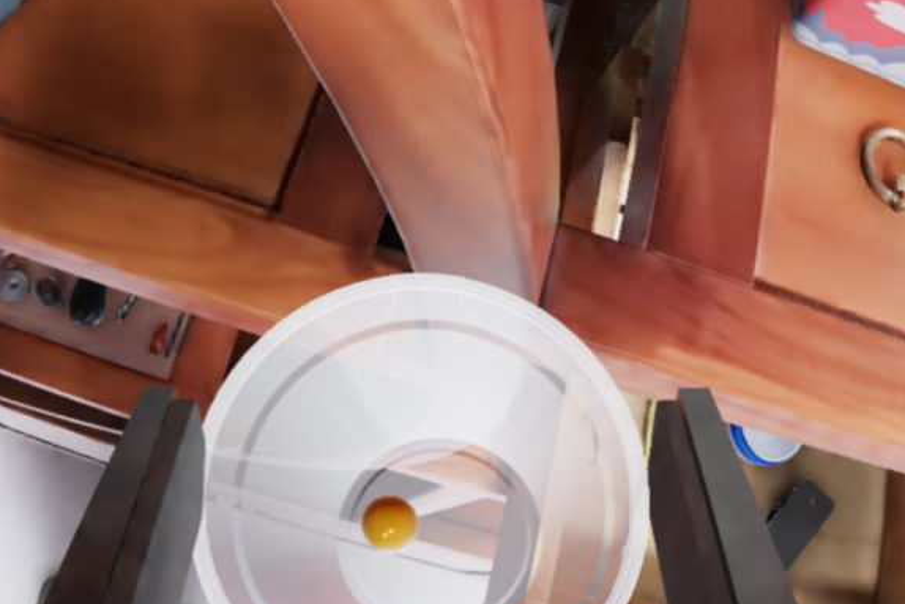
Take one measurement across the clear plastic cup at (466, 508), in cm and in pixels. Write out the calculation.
Actual size ≈ 5.9 cm
Edge pixels: (203, 489), (647, 522)
Size in pixels = √((647 - 203)² + (522 - 489)²) = 445 px
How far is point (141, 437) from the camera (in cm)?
10.5
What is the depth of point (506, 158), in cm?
13.8
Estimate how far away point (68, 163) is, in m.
0.255
